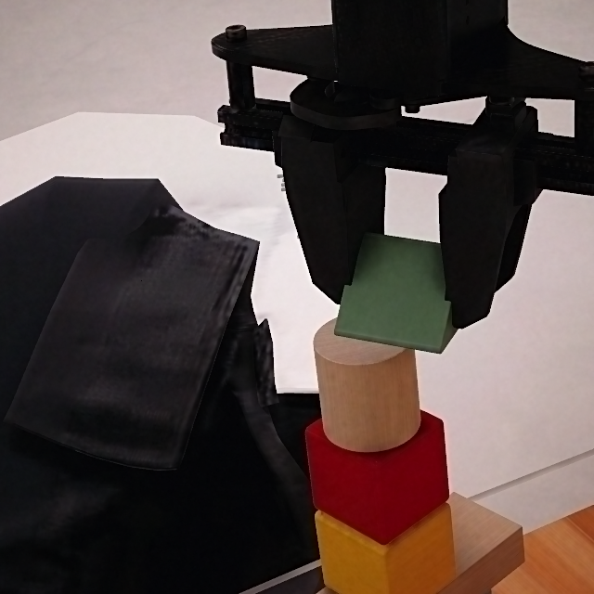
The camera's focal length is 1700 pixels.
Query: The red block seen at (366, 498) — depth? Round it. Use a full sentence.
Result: The distance from the camera to the red block seen at (366, 498) comes out to 48 cm.
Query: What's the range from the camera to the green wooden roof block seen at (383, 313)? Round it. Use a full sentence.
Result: The z-distance from the camera to the green wooden roof block seen at (383, 313) is 43 cm.
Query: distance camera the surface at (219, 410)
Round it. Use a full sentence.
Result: Measured from the camera, the surface at (219, 410) is 78 cm away.
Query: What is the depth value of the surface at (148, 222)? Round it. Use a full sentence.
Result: Looking through the camera, the surface at (148, 222) is about 95 cm away.
